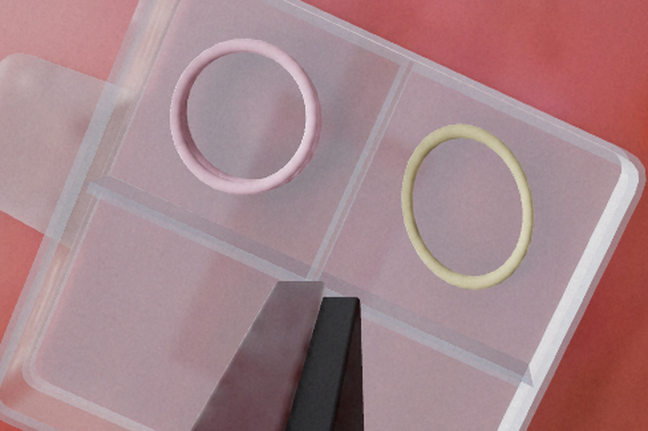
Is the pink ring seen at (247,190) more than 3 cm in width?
no

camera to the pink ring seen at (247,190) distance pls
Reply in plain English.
Approximately 13.1 cm.

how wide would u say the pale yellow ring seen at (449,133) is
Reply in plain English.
Just about 1.8 cm.

